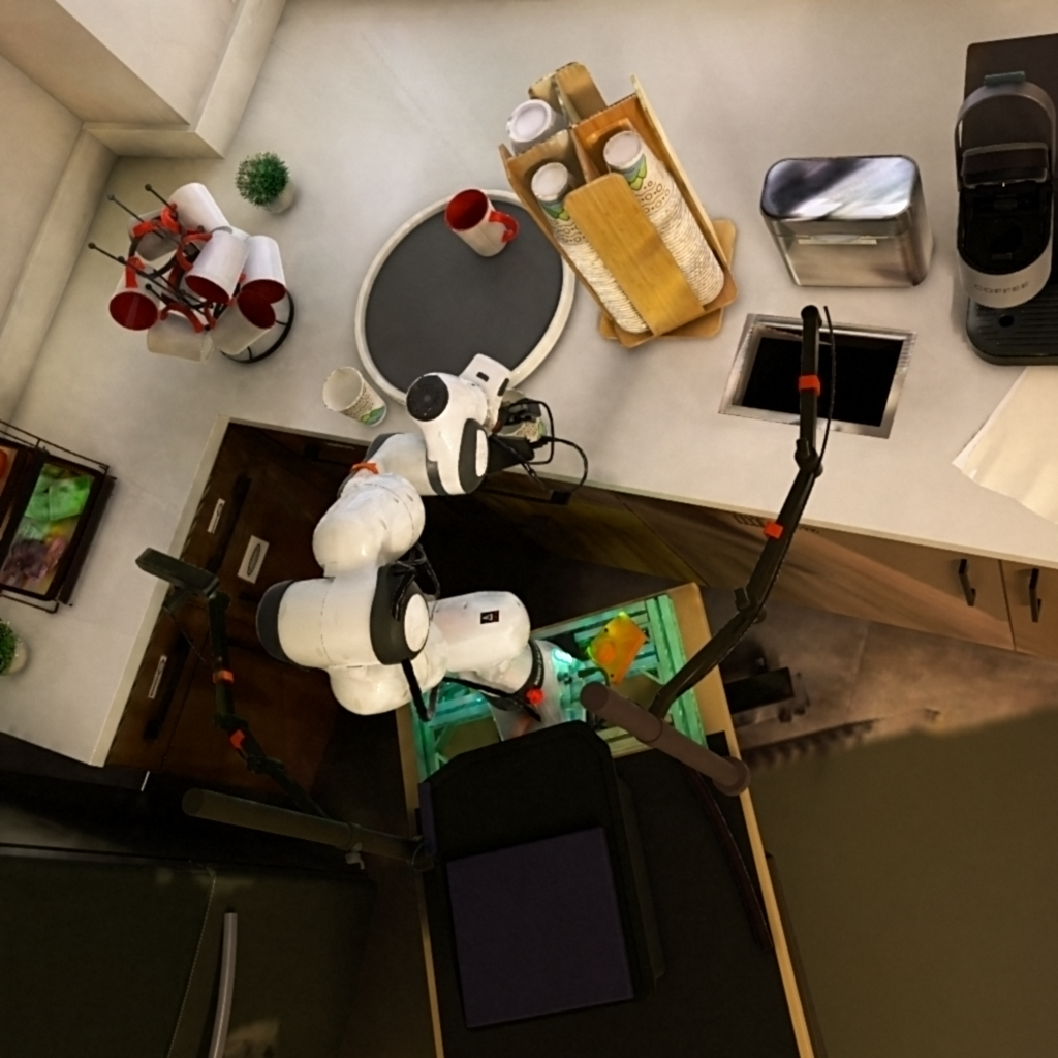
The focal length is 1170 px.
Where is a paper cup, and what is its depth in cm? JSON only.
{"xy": [370, 406], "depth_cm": 221.3}
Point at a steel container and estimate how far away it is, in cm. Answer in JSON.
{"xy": [874, 237], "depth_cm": 178.8}
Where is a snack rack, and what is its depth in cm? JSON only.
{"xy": [12, 526], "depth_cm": 234.1}
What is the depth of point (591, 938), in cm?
168.9
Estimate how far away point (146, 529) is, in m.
2.43
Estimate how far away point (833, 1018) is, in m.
2.43
